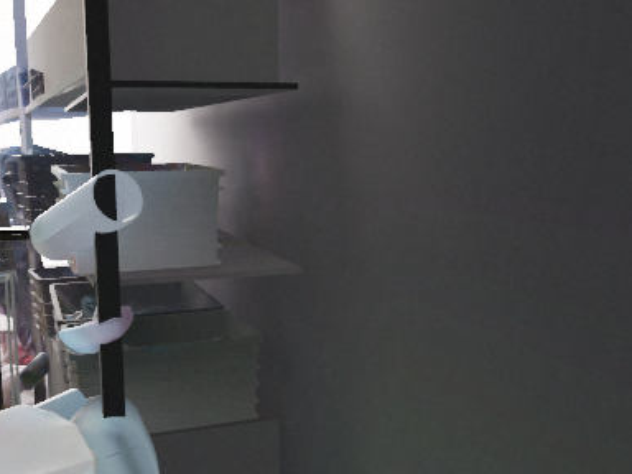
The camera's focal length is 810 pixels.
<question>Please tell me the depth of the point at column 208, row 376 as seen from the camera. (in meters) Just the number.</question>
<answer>1.81</answer>
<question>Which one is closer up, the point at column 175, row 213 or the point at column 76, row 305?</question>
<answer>point at column 175, row 213</answer>
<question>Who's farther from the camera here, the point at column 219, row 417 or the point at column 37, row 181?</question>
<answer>point at column 37, row 181</answer>
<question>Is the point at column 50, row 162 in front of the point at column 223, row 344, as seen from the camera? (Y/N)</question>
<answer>N</answer>
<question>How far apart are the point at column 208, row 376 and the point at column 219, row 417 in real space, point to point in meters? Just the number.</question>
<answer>0.11</answer>
